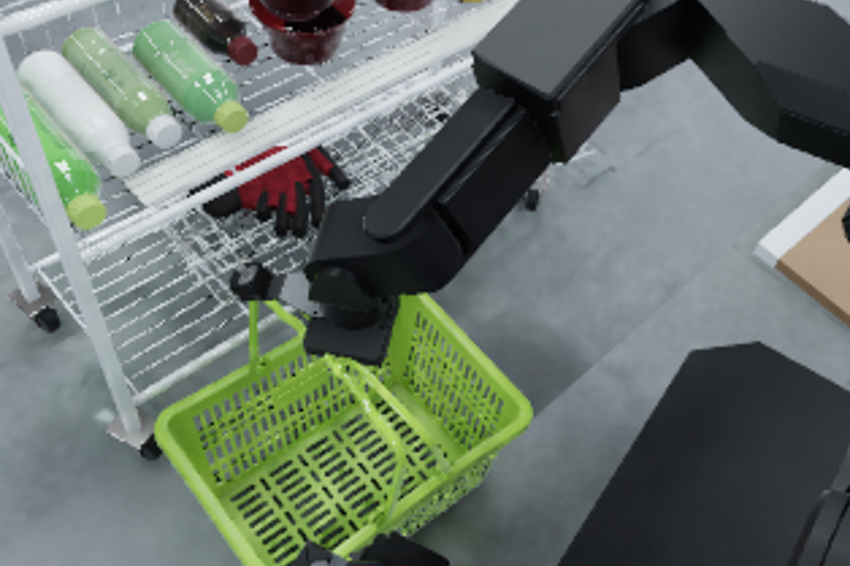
1. Tell me the width of the green bottle near column 196, row 88 in the real world. I need it in centimeters.
5.9cm
2. What is the true 3D distance from the white grooved strip near column 269, row 125 to the green bottle near column 196, row 88 (centimeters)?
8.6cm
3. From this vantage point, how far off is the dark drink container near column 223, row 23 (centimeters)?
107.3cm
